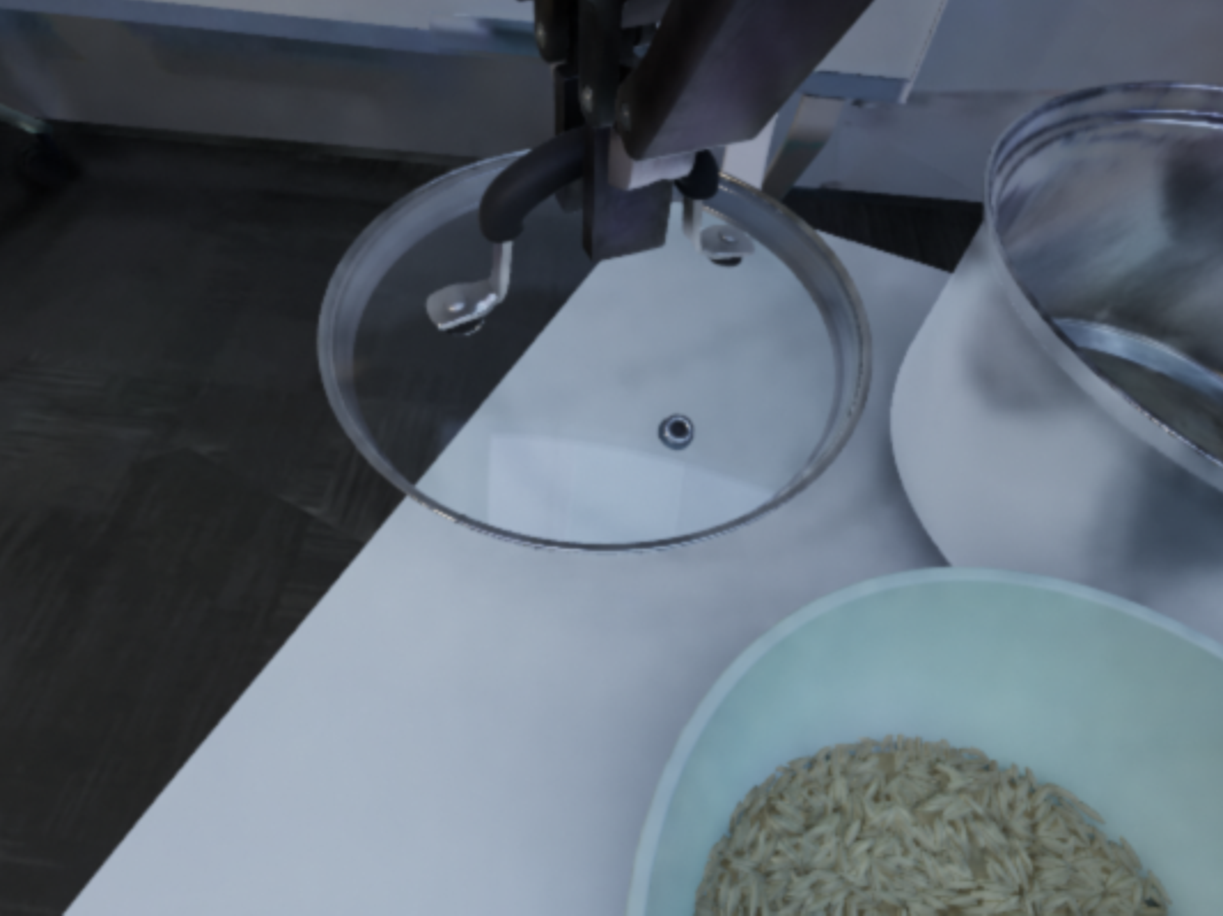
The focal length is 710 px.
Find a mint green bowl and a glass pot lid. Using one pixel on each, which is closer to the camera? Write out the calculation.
Mint green bowl: at (1208, 740), depth ≈ 15.0 cm
Glass pot lid: at (613, 356), depth ≈ 19.0 cm
Comparison: 15.0 < 19.0
Closer to the camera: mint green bowl
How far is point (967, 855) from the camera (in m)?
0.167
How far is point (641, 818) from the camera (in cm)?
18.8
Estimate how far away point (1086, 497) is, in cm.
16.8
